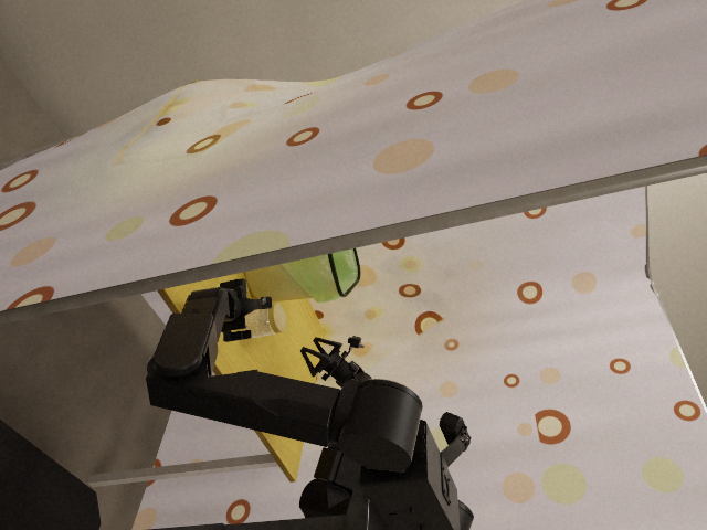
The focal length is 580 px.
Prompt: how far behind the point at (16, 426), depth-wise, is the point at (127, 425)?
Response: 0.5 meters

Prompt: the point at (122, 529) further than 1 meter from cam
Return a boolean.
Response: True

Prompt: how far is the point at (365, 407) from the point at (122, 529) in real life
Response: 1.6 meters

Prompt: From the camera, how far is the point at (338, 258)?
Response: 1.8 meters

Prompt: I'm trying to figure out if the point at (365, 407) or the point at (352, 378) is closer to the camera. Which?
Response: The point at (365, 407)

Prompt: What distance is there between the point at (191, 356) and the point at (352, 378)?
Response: 0.6 meters

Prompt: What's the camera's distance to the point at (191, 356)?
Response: 1.0 meters

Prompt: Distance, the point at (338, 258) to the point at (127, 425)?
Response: 1.1 meters

